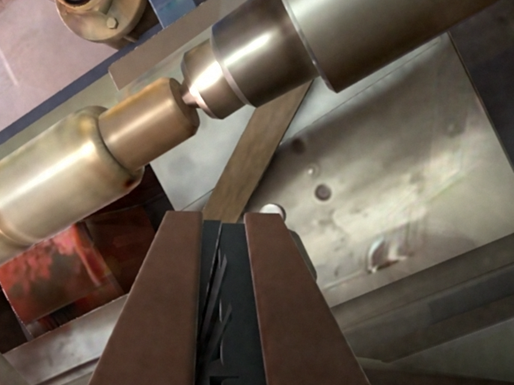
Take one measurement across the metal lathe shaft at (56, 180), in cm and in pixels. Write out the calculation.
Actual size ≈ 3.6 cm
Endpoints: (33, 138), (79, 219)
Apparent size = √((79 − 33)² + (219 − 138)²) = 93 px
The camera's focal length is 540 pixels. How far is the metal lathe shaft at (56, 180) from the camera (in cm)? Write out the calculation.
Depth = focal length × actual size ÷ apparent size = 540 × 3.6 ÷ 93 = 20.9 cm
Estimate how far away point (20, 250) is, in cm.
23.0
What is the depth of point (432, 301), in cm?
26.6
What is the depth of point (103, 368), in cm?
3.6
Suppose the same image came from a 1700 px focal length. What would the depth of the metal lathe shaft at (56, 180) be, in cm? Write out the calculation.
Depth = focal length × actual size ÷ apparent size = 1700 × 3.6 ÷ 93 = 65.8 cm
